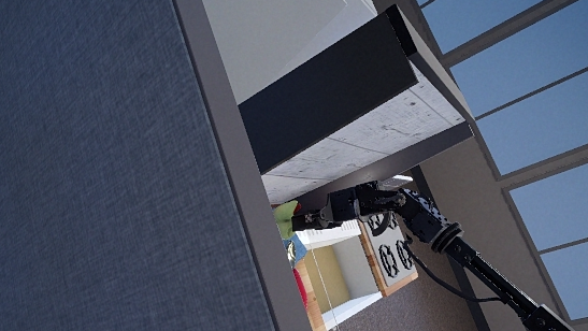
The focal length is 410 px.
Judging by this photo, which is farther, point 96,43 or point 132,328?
point 96,43

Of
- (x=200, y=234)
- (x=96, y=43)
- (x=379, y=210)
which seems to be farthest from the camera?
(x=379, y=210)

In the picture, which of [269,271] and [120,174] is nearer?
[269,271]

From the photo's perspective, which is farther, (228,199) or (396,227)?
(396,227)

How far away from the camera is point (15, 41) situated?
42.0cm

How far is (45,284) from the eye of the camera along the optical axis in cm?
37.6

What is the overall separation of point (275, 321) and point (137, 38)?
0.227 m

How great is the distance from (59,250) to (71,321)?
64 millimetres

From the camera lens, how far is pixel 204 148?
0.263 meters

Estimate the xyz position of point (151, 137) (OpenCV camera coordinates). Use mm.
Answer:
(-104, -21, 294)

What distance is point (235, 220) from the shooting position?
24.7 centimetres

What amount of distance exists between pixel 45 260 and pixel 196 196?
0.215m

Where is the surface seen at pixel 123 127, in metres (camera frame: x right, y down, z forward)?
(-0.133, -0.030, 0.313)

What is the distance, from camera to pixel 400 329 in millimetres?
2339

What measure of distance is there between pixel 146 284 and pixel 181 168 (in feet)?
0.303

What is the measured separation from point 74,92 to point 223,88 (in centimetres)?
15.9

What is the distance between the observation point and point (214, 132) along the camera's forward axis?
0.857 ft

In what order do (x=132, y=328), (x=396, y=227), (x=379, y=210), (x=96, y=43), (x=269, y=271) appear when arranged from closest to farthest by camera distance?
1. (x=269, y=271)
2. (x=132, y=328)
3. (x=96, y=43)
4. (x=379, y=210)
5. (x=396, y=227)

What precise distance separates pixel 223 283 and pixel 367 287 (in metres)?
0.837

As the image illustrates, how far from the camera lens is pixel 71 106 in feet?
1.167

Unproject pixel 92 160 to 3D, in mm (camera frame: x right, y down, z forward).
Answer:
(-168, -4, 335)

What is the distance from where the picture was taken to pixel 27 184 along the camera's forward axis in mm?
400

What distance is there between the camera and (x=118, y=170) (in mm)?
315
